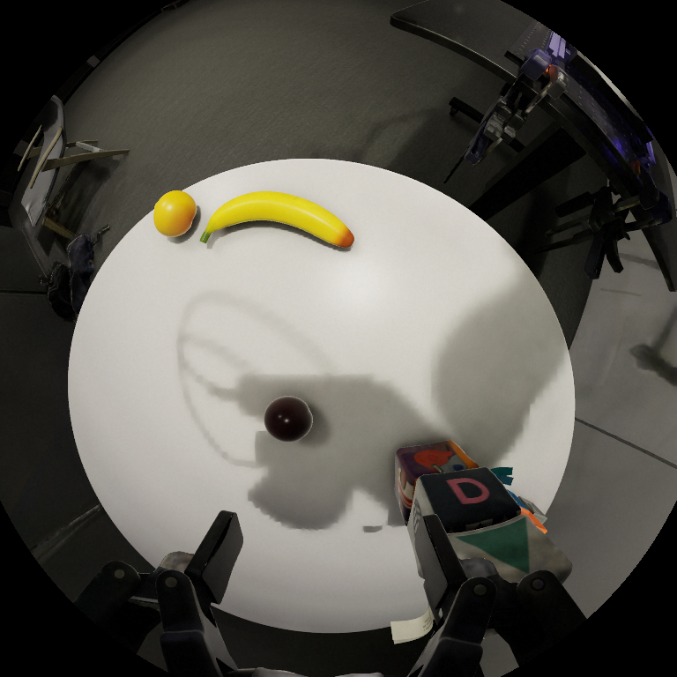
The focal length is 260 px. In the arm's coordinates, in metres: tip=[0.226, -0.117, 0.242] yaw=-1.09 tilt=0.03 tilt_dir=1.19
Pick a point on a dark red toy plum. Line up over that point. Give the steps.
Dark red toy plum: at (287, 421)
Going straight down, the gripper lands at: (337, 394)
Offset right in the picture ≈ -0.049 m
Offset up in the picture ≈ -0.016 m
Picture right, in the arm's axes = (cos(yaw), sin(yaw)) = (cos(-1.09), sin(-1.09)) = (0.462, -0.887)
Picture up, in the arm's axes = (-sin(yaw), cos(yaw)) = (0.887, 0.462)
Move = offset right · picture right + offset up · picture up = -0.049 · (0.462, -0.887) + (-0.016) · (0.887, 0.462) = (-0.037, 0.036) m
Target = tip + move = (0.226, -0.117) + (-0.037, 0.036) = (0.189, -0.081) m
Distance to move = √((-0.037)² + 0.036²) = 0.052 m
Lined up before the move (within 0.02 m)? 0.052 ≥ 0.02, so no
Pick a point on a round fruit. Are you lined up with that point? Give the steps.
Round fruit: at (172, 223)
Going straight down, the gripper lands at: (337, 394)
Offset right in the picture ≈ -0.197 m
Offset up in the picture ≈ 0.208 m
Picture right, in the arm's axes = (cos(yaw), sin(yaw)) = (cos(-1.09), sin(-1.09)) = (0.462, -0.887)
Picture up, in the arm's axes = (-sin(yaw), cos(yaw)) = (0.887, 0.462)
Move = offset right · picture right + offset up · picture up = -0.197 · (0.462, -0.887) + 0.208 · (0.887, 0.462) = (0.093, 0.271) m
Target = tip + move = (0.226, -0.117) + (0.093, 0.271) = (0.319, 0.154) m
Distance to move = √(0.093² + 0.271²) = 0.287 m
Lined up (within 0.02 m)? 0.287 ≥ 0.02, so no
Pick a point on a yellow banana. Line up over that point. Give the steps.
Yellow banana: at (270, 207)
Going straight down, the gripper lands at: (337, 394)
Offset right in the picture ≈ -0.072 m
Offset up in the picture ≈ 0.211 m
Picture right, in the arm's axes = (cos(yaw), sin(yaw)) = (cos(-1.09), sin(-1.09)) = (0.462, -0.887)
Picture up, in the arm's axes = (-sin(yaw), cos(yaw)) = (0.887, 0.462)
Move = offset right · picture right + offset up · picture up = -0.072 · (0.462, -0.887) + 0.211 · (0.887, 0.462) = (0.154, 0.161) m
Target = tip + move = (0.226, -0.117) + (0.154, 0.161) = (0.380, 0.044) m
Distance to move = √(0.154² + 0.161²) = 0.223 m
Lined up before the move (within 0.02 m)? 0.223 ≥ 0.02, so no
